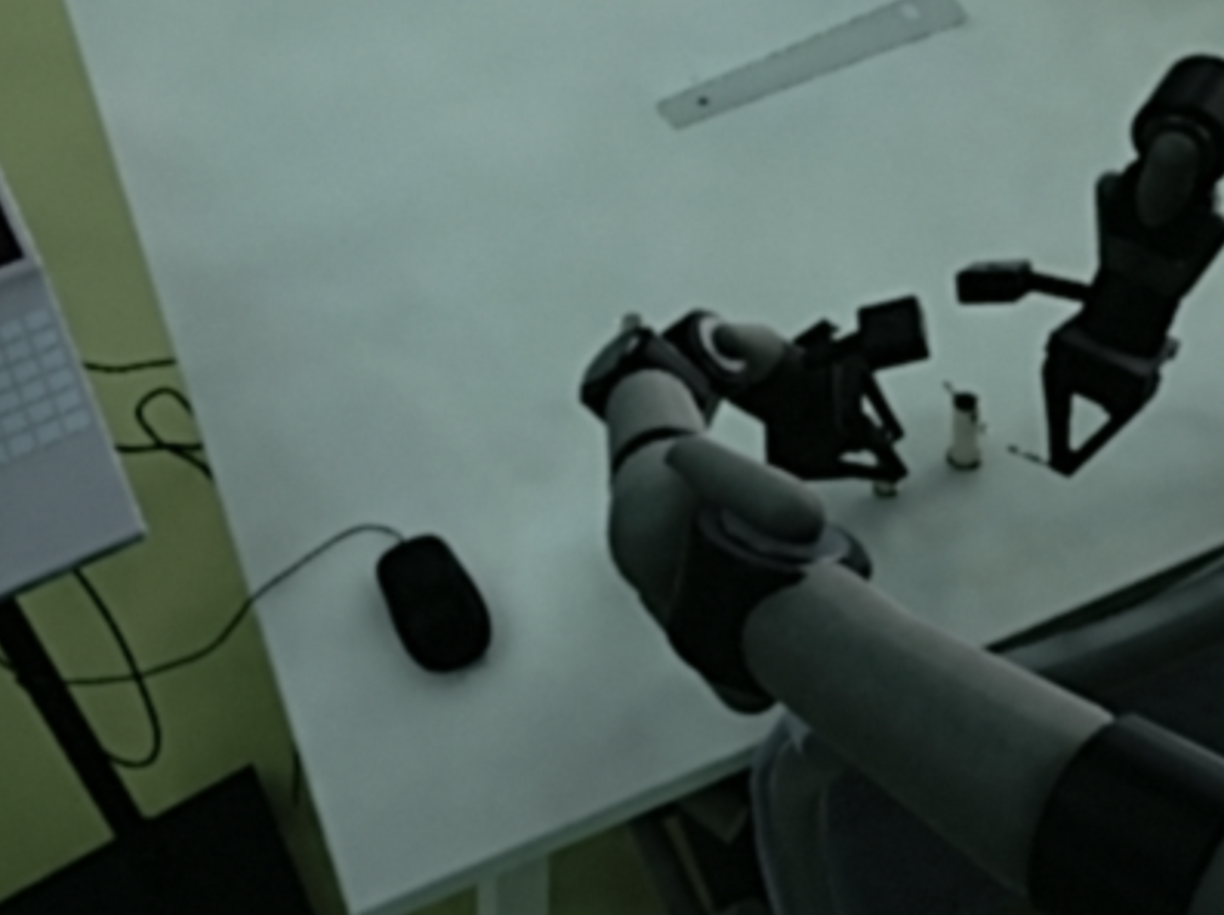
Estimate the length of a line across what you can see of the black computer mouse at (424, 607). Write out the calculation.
Actual span ≈ 6.2 cm
Endpoints: (391, 624), (474, 583)
Apparent span = √((474 - 391)² + (624 - 583)²) = 93 px
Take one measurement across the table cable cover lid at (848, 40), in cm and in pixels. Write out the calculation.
Actual span ≈ 29.5 cm
Endpoints: (659, 111), (958, 0)
Apparent span = √((958 - 659)² + (111 - 0)²) = 319 px
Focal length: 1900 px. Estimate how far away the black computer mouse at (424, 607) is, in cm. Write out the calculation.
Distance = focal length × actual span / apparent span = 1900 × 6.2 / 93 = 126.7 cm
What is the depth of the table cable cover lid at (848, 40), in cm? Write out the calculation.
Distance = focal length × actual span / apparent span = 1900 × 29.5 / 319 = 175.7 cm
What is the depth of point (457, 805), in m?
1.215
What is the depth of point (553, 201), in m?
1.600
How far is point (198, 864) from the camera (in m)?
1.991
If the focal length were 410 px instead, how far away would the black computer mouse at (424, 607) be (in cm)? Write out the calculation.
Distance = focal length × actual span / apparent span = 410 × 6.2 / 93 = 27.3 cm
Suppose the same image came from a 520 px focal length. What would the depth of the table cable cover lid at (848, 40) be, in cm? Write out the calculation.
Distance = focal length × actual span / apparent span = 520 × 29.5 / 319 = 48.1 cm
